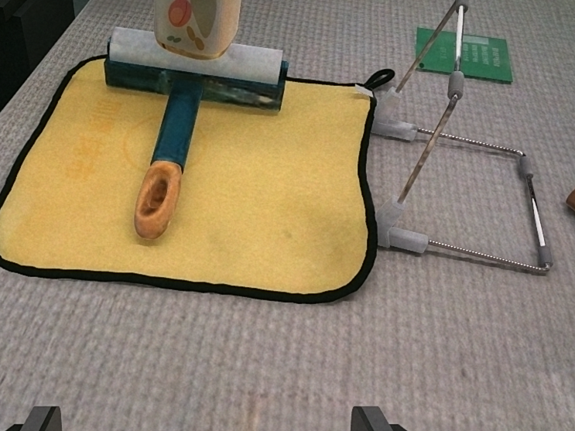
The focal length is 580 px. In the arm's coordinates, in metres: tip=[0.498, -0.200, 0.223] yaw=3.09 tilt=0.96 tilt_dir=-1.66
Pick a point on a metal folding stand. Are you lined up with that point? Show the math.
Metal folding stand: pixel (395, 207)
Spot straight below the gripper: below the image
Error right in the image ≈ 0.140 m
Error up in the image ≈ 0.211 m
Image right, in the arm's axes = (cos(yaw), sin(yaw)) = (cos(3.09), sin(3.09)) = (-0.999, 0.052)
Image up, in the arm's axes = (-sin(yaw), cos(yaw)) = (-0.052, -0.999)
Move = error right × image right + error up × image up = 0.140 × (-0.999, 0.052) + 0.211 × (-0.052, -0.999) = (-0.151, -0.204) m
Target = tip + move = (0.498, -0.200) + (-0.151, -0.204) = (0.347, -0.404) m
Length of the move = √((-0.151)² + (-0.204)²) = 0.254 m
Lined up (within 0.02 m)? 0.254 ≥ 0.02, so no
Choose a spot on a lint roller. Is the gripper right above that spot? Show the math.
Lint roller: pixel (167, 165)
Spot straight below the gripper: below the image
Error right in the image ≈ -0.022 m
Error up in the image ≈ 0.264 m
Image right, in the arm's axes = (cos(yaw), sin(yaw)) = (cos(3.09), sin(3.09)) = (-0.999, 0.052)
Image up, in the arm's axes = (-sin(yaw), cos(yaw)) = (-0.052, -0.999)
Move = error right × image right + error up × image up = -0.022 × (-0.999, 0.052) + 0.264 × (-0.052, -0.999) = (0.008, -0.265) m
Target = tip + move = (0.498, -0.200) + (0.008, -0.265) = (0.506, -0.465) m
Length of the move = √(0.008² + (-0.265)²) = 0.265 m
Lined up (within 0.02 m)? 0.265 ≥ 0.02, so no
